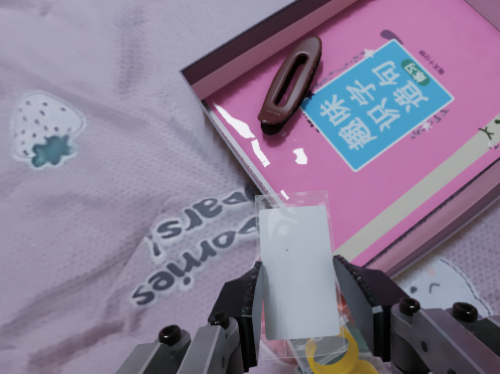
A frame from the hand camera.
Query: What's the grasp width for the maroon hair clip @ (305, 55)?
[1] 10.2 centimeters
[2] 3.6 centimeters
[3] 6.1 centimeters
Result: 2
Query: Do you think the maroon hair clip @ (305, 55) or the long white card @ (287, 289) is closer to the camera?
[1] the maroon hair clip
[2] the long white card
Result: 2
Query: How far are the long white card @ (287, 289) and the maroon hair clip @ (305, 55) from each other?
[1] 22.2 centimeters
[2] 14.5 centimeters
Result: 1
